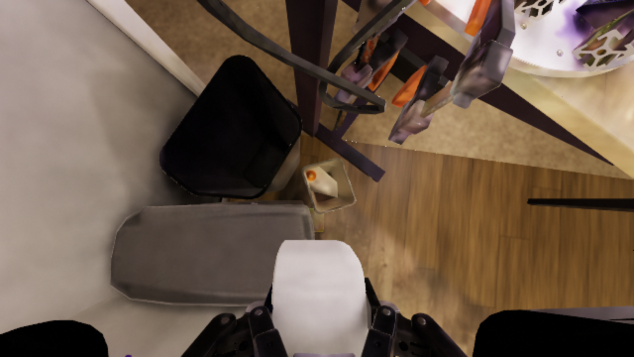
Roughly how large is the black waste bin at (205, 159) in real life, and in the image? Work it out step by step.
Physical size ≈ 36.4 cm
Edge pixels: (202, 196), (278, 90)
Size in the image = sqrt((278 - 202)^2 + (196 - 90)^2) = 130 px
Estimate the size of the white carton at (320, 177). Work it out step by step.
Physical size ≈ 12.4 cm
Edge pixels: (318, 166), (325, 194)
Size in the image = sqrt((325 - 318)^2 + (194 - 166)^2) = 29 px
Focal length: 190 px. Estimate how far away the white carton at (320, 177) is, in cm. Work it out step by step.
Distance from the camera = focal length * physical size / size in the image = 190 * 12.4 / 29 = 81.2 cm
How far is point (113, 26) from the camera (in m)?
0.393
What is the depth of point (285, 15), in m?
1.145
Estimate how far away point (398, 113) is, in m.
1.129
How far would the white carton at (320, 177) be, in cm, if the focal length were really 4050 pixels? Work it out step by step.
Distance from the camera = focal length * physical size / size in the image = 4050 * 12.4 / 29 = 1731.7 cm
